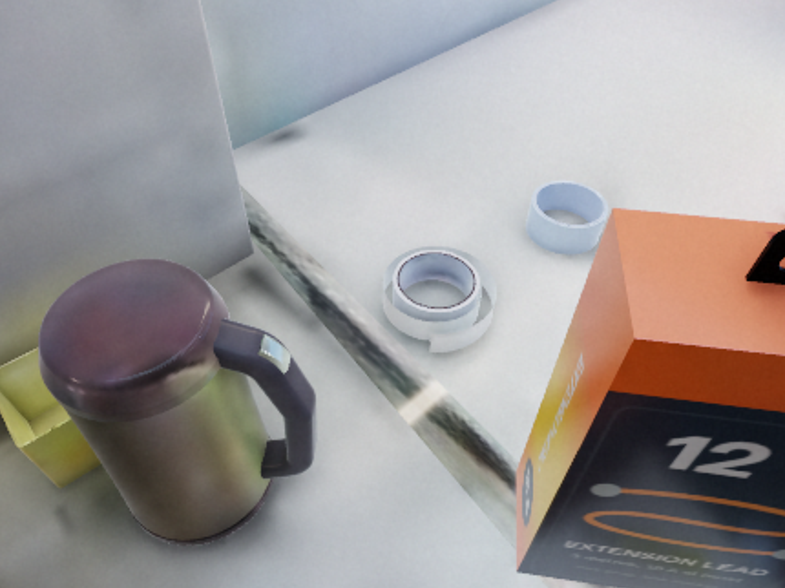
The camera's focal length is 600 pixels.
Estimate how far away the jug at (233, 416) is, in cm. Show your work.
Physical size: about 16.4 cm
Edges: (118, 491), (302, 373)
Size in pixels = sqrt((302 - 118)^2 + (491 - 373)^2) = 219 px
Distance = focal length * physical size / size in pixels = 600 * 16.4 / 219 = 44.9 cm
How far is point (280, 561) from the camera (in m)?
0.49
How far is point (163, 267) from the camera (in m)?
0.41
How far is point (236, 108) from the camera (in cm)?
85.3
